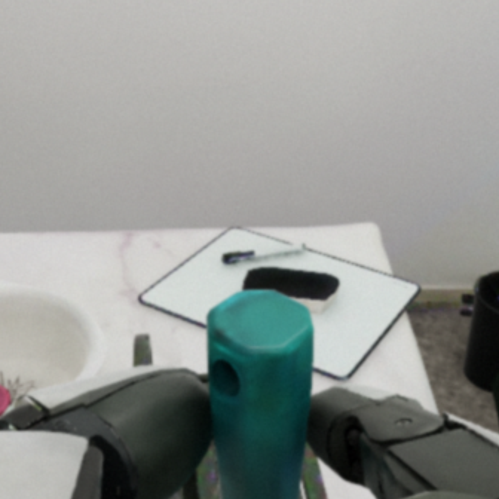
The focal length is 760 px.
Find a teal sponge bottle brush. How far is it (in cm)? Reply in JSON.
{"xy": [245, 349], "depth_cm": 15.5}
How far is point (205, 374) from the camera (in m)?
0.559
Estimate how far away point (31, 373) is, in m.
0.782
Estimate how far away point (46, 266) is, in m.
1.017
